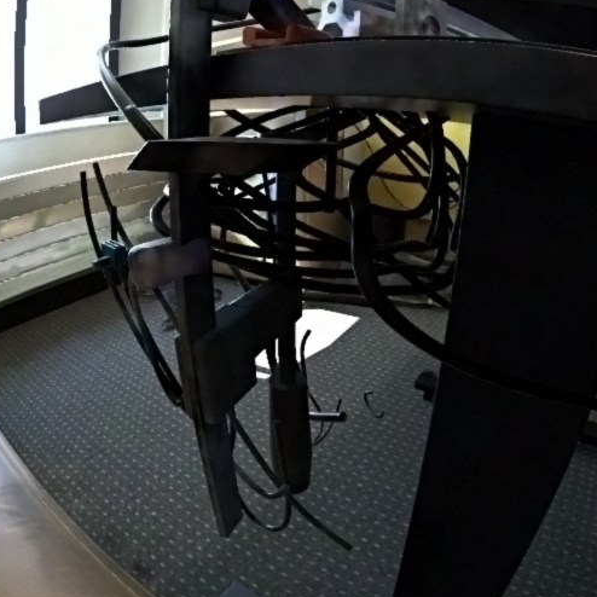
Prompt: Distance to point [149, 317] exceeds distance to the black cord near [119, 94] by how much, in cm? Digits only.
Response: 156.6

Prompt: Need the closer of point [197, 492] and point [215, 461] to the camera.
Response: point [215, 461]

Prompt: Please determine how far apart the black cord near [119, 94] and point [149, 317] are. (in cm) Digits only.
Response: 165.8

Prompt: distance camera point [17, 580]
(in cm) Digits only.
Response: 21.6

Prompt: For this image, determine the depth of point [409, 135]. (in cm) Digits only.
Response: 21.1

